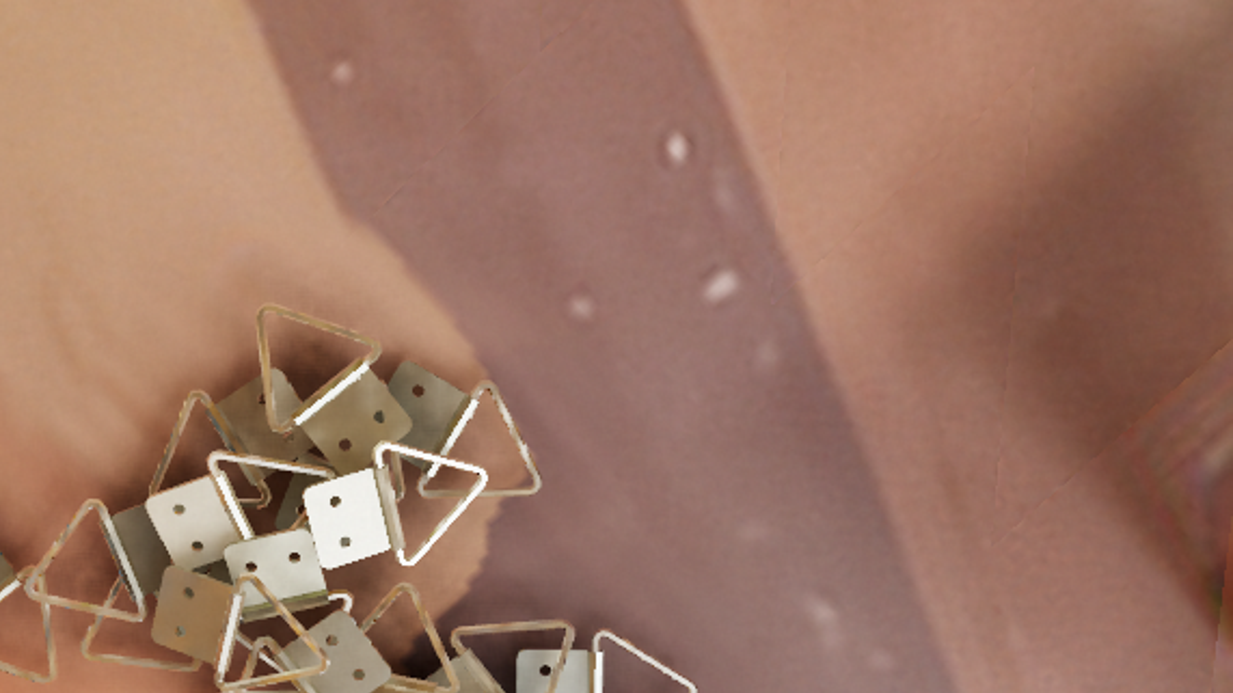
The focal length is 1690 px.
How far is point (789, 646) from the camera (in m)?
0.285
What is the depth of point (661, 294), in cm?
27.4
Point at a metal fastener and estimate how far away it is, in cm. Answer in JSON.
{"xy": [329, 409], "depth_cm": 27.1}
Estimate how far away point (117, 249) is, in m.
0.275
